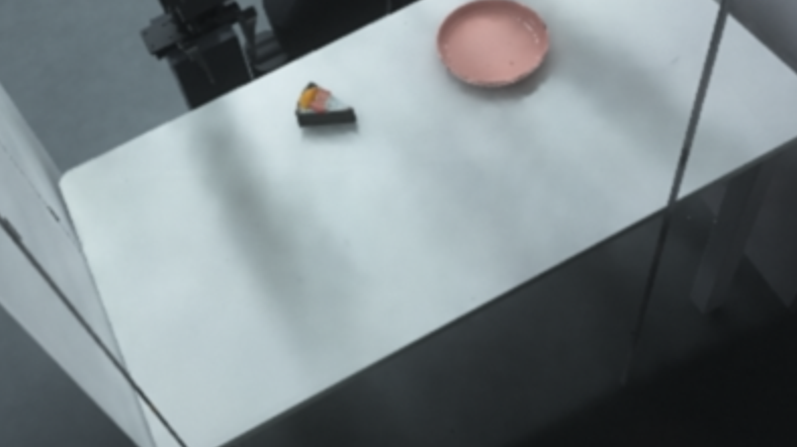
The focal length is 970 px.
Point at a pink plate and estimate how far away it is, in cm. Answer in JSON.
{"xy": [474, 41], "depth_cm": 177.6}
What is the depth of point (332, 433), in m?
2.147
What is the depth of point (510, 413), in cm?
210.3
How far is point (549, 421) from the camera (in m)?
2.078
